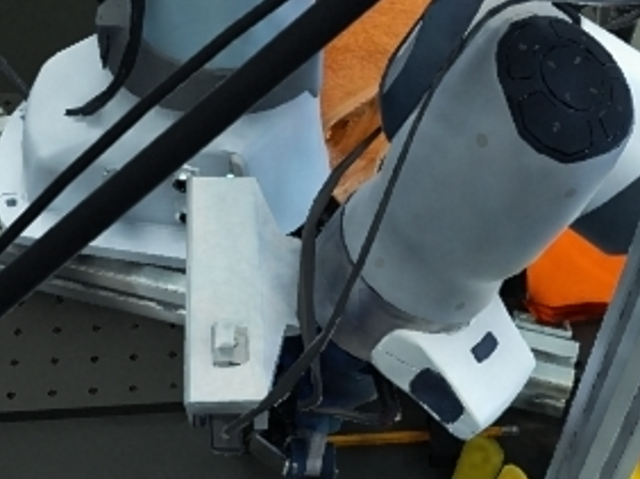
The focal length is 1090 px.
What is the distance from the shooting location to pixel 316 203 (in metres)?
0.547

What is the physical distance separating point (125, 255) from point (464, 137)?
33.2 centimetres

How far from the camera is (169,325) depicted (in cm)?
76.9

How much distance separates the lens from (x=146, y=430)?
72.6 centimetres

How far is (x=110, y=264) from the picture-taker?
746mm

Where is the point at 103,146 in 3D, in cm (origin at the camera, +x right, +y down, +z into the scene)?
(-6.1, -2.6, 31.8)

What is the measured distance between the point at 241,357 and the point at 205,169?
7.77 inches

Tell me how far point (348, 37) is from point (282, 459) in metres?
0.391

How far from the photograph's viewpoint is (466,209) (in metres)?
0.462

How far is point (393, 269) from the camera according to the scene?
50.6 centimetres

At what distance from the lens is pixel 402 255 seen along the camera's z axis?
0.499m

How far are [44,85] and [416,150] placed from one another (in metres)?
0.337

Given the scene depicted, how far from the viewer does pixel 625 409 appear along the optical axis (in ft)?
1.455

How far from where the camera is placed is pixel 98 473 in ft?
2.312

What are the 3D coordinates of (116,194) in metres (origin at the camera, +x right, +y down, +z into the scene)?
(-0.077, -0.017, 0.430)

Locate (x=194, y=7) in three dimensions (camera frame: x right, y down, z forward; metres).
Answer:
(-0.067, -0.125, 0.611)

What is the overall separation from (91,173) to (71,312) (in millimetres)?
117

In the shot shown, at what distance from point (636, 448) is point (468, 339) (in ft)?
0.343
